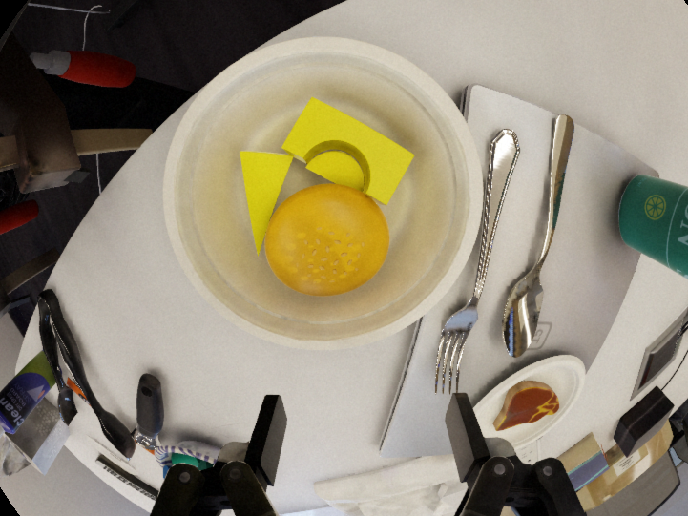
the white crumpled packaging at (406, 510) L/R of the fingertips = right
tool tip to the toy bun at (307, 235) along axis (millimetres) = 39
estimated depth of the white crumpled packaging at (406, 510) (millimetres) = 300
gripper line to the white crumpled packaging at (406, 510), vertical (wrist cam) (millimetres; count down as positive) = 330
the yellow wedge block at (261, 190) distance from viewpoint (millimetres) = 142
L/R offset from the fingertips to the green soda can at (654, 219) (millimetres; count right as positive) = 207
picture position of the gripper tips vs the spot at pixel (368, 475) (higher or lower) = higher
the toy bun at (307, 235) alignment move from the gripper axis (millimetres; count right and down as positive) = [-28, -67]
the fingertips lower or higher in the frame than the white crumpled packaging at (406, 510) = higher
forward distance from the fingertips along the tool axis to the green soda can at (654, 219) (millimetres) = 32
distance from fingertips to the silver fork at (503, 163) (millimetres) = 153
